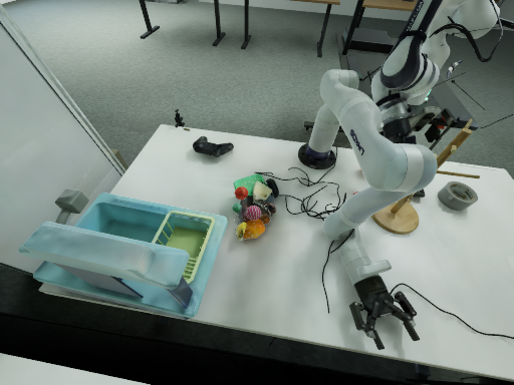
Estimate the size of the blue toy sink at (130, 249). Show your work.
Real span: about 32.7 cm
Edge pixels: (38, 227), (211, 269)
Apparent span = sqrt((211 - 38)^2 + (269 - 227)^2) = 178 px
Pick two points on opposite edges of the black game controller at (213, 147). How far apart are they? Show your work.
Real span: about 14.5 cm
Edge pixels: (193, 143), (228, 151)
Apparent span = sqrt((228 - 193)^2 + (151 - 143)^2) = 36 px
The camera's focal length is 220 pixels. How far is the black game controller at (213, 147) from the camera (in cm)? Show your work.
Distance = focal length * real span / apparent span = 220 * 14.5 / 36 = 88.6 cm
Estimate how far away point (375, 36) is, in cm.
158.6
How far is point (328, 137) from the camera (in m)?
0.831
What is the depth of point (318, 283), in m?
0.627
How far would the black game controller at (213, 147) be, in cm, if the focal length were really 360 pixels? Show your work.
Distance = focal length * real span / apparent span = 360 * 14.5 / 36 = 145.0 cm
